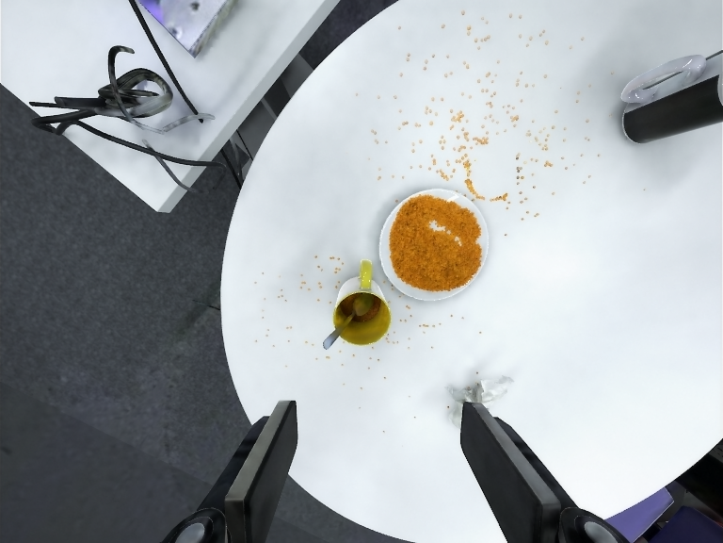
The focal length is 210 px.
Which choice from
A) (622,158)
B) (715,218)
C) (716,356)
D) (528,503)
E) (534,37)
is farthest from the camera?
(716,356)

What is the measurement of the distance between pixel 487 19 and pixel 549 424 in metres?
0.770

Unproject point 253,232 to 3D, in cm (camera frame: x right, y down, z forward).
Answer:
(-18.4, -6.7, 36.5)

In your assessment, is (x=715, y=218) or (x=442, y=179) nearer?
(x=442, y=179)

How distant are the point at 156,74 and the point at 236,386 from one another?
508 millimetres

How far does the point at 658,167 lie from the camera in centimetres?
37.5

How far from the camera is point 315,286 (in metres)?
0.389

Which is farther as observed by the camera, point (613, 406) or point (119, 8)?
point (613, 406)

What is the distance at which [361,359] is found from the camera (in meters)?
0.423

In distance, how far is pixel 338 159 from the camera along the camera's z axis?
34.9 cm

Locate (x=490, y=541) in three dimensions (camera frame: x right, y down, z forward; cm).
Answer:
(32.8, 68.4, 54.2)

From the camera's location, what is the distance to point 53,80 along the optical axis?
0.285 metres

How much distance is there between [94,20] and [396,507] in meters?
1.003

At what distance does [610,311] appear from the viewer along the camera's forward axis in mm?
427

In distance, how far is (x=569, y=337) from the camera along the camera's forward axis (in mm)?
434

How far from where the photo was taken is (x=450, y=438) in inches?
18.57

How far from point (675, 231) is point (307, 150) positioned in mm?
688
